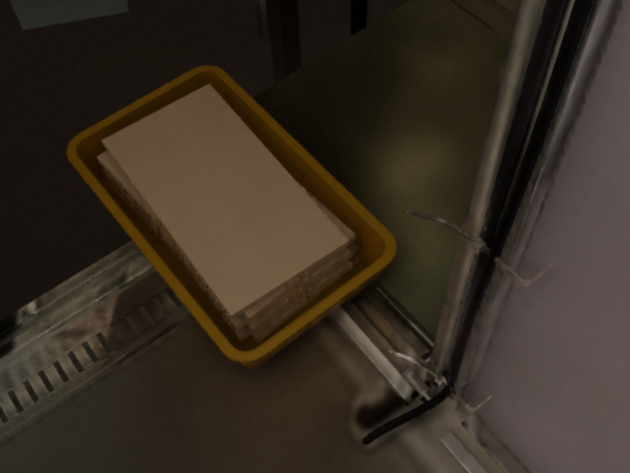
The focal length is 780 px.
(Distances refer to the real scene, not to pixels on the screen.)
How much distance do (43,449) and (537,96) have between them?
39.9 cm

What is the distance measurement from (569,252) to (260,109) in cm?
33.0

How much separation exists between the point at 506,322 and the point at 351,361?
15.4 cm

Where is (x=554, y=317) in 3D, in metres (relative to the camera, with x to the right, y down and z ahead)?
(0.114, 0.039, 0.372)

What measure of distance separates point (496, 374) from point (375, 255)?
136mm

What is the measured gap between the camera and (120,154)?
22.97 inches

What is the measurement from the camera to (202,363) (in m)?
0.55

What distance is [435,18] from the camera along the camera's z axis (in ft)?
2.33

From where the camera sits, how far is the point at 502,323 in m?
0.42

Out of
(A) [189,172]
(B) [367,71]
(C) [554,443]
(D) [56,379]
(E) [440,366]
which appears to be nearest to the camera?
(C) [554,443]

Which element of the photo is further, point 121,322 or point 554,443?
point 121,322

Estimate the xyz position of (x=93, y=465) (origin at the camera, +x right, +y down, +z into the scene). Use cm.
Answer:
(-14.4, 14.9, 50.9)

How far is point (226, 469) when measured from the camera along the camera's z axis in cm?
50.4

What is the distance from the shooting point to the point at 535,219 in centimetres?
33.5

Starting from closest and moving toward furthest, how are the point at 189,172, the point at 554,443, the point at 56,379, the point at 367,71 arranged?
the point at 554,443
the point at 56,379
the point at 189,172
the point at 367,71

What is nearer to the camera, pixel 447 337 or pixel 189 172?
pixel 447 337

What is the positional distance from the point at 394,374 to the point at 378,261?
7.7cm

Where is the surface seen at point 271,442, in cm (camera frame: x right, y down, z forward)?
(-2.8, 13.5, 51.3)

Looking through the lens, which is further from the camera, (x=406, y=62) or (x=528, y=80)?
(x=406, y=62)

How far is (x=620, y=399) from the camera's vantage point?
362mm

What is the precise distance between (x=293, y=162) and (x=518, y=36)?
13.30 inches

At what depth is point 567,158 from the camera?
30.1cm

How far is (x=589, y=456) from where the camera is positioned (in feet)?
1.37
